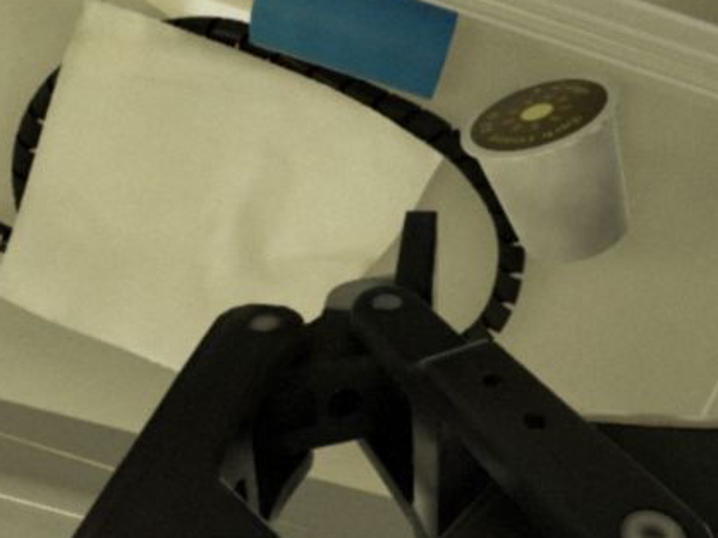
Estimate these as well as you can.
distance, fingertips to the coffee pod:
5 cm
sideways alignment to the blue cylinder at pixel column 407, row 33:
Left 4 cm
forward reach from the jaw tips to the white paper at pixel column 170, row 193:
8 cm
